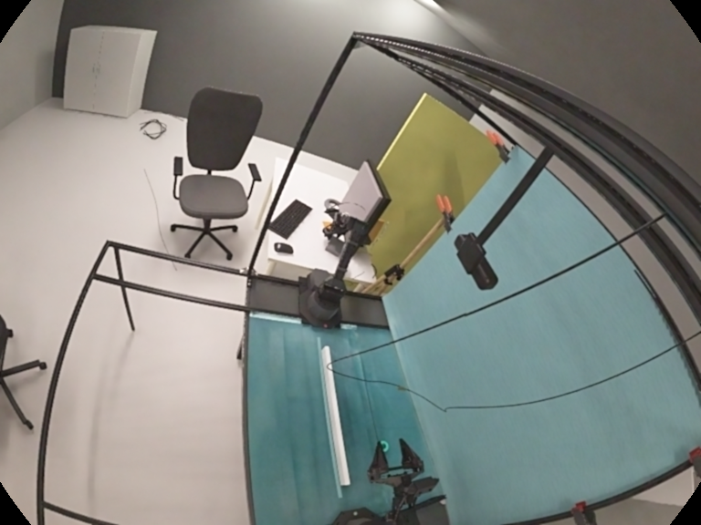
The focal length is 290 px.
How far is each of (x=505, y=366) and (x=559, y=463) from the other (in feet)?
1.284

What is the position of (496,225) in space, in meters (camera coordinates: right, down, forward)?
(0.178, -0.045, 0.315)

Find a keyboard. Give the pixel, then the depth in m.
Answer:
[287,219], 1.589 m

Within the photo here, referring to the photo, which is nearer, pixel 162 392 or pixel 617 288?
pixel 617 288

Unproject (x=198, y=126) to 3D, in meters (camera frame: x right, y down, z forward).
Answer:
(-1.062, -0.954, 1.640)

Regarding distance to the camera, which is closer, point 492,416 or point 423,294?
point 492,416

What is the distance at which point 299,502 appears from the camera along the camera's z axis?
66.0cm

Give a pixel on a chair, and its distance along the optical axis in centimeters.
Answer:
(208, 132), 170.5 centimeters

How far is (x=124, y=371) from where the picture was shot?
1.178m

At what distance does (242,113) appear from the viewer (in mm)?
1730

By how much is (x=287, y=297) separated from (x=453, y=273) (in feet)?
2.340

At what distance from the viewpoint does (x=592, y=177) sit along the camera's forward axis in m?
0.198

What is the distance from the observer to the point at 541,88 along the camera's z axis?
0.127 meters

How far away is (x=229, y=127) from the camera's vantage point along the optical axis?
175.8 centimetres

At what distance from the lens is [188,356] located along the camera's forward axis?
1463 mm

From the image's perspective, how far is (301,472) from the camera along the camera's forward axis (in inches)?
29.11

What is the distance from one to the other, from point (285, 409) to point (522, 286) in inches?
35.64

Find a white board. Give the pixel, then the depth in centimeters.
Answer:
[331,402], 94.2 centimeters

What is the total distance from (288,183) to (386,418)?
157.4 centimetres

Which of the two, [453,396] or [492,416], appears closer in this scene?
[492,416]
